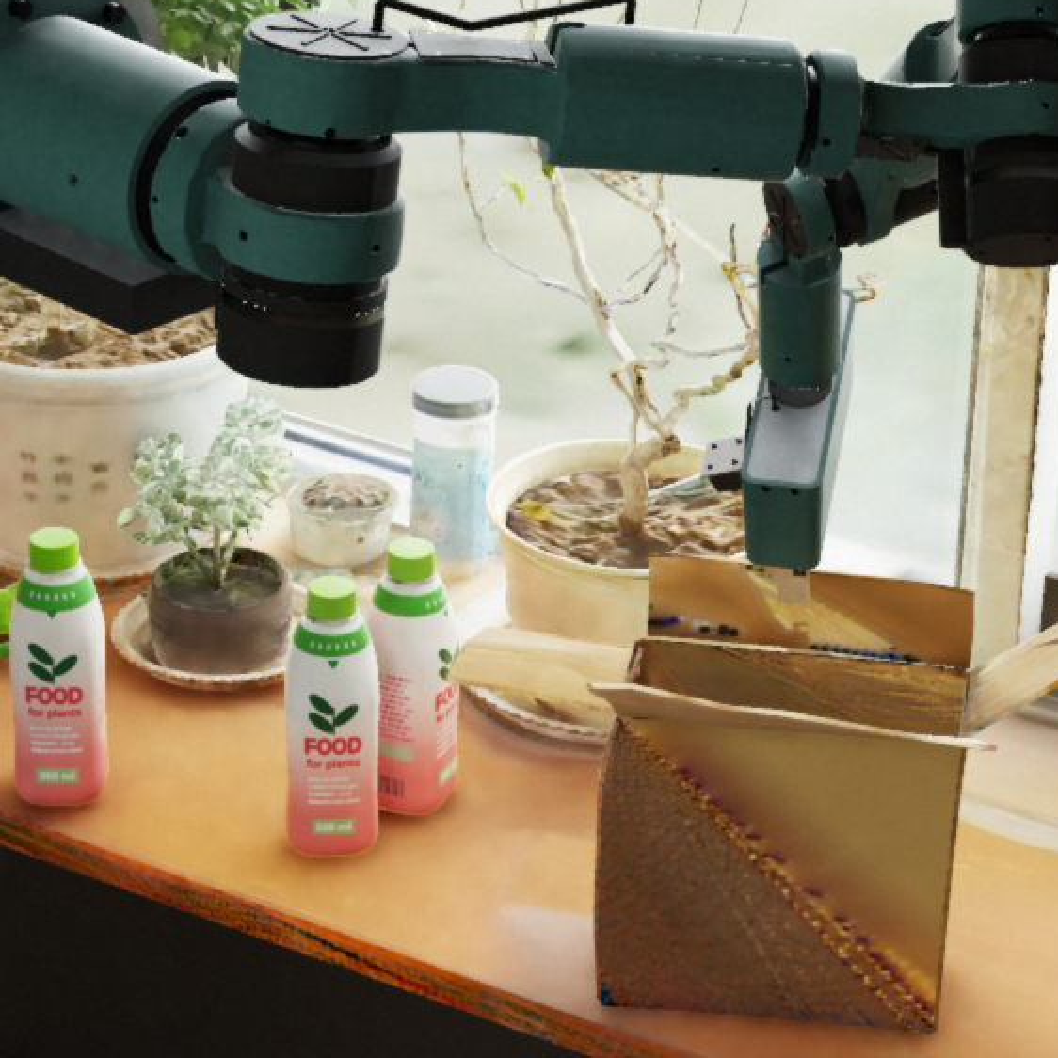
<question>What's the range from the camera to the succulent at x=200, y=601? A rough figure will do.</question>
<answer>Its depth is about 2.7 m.</answer>
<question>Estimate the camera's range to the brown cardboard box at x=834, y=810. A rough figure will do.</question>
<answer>About 2.3 m from the camera.</answer>
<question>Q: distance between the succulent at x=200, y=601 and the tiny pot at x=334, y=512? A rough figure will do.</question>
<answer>Somewhere around 0.2 m.</answer>
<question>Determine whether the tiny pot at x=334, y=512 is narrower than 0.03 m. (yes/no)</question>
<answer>no</answer>
